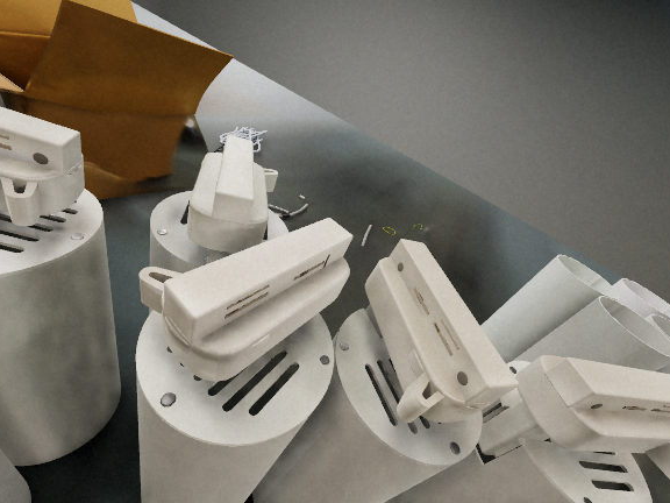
I need to know if the lamp located at [202, 410] is closer than 0.05m to the camera.
a) No b) Yes
Answer: a
Tell me the distance between the camera and the spot at [99, 78].
a) 0.59m b) 0.33m
Answer: b
distance camera the spot at [173, 108]
a) 0.45m b) 0.25m
Answer: a
Is the spot at [451, 232] or the spot at [91, 270] the nearer one?
a) the spot at [451, 232] b) the spot at [91, 270]
Answer: b
